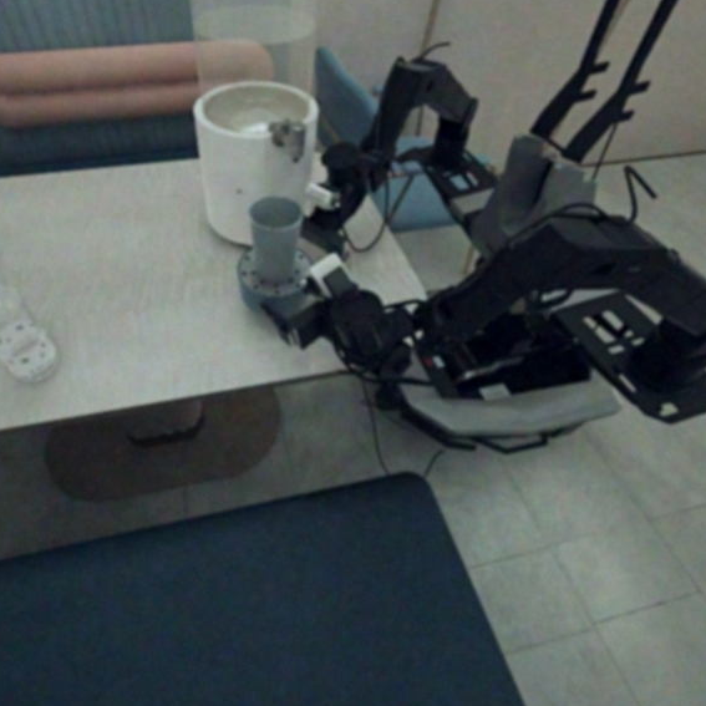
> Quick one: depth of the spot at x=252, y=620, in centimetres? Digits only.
73.9
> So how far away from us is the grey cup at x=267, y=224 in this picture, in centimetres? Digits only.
58.7
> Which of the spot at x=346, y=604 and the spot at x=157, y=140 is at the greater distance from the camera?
spot at x=157, y=140
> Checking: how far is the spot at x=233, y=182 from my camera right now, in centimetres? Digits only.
64.1
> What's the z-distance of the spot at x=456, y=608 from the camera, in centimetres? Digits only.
82.4
